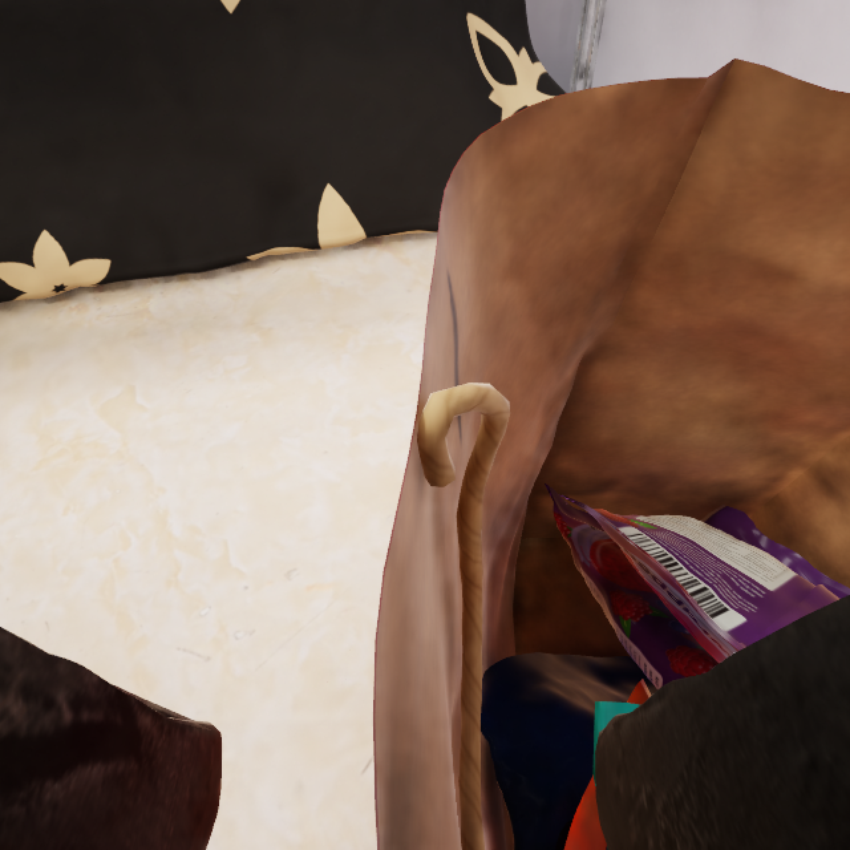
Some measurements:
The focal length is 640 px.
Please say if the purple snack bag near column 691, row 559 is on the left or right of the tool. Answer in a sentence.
From the hand's current position, the purple snack bag near column 691, row 559 is to the right.
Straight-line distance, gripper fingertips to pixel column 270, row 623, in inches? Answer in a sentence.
From the end effector fingertips to pixel column 270, row 623 it is 10.8 inches.
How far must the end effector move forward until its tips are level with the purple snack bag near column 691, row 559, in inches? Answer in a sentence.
Along the gripper's pointing direction, the purple snack bag near column 691, row 559 lies ahead of the fingertips by 4.0 inches.
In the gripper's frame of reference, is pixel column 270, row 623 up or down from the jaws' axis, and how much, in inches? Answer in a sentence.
The TCP, moving up or down in the end effector's frame to center on pixel column 270, row 623, needs to go 4.4 inches down.
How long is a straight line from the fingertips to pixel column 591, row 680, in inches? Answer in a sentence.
The gap between the jaw tips and pixel column 591, row 680 is about 8.4 inches.
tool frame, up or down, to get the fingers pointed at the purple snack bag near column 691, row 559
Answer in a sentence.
For pointing at the purple snack bag near column 691, row 559, the required vertical shift in gripper coordinates is down.
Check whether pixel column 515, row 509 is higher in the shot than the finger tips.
Yes.
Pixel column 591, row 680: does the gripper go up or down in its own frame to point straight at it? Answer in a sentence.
In the end effector's frame, pointing straight at pixel column 591, row 680 requires the gripper to move down.
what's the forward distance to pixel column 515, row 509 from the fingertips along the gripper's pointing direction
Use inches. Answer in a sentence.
Projected onto the approach axis, the distance from the fingertips to pixel column 515, row 509 comes to 6.5 inches.
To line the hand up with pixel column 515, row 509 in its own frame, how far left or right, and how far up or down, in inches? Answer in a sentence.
Aligning the claw with pixel column 515, row 509 in gripper coordinates takes 1.5 inches to the right and 1.1 inches down.
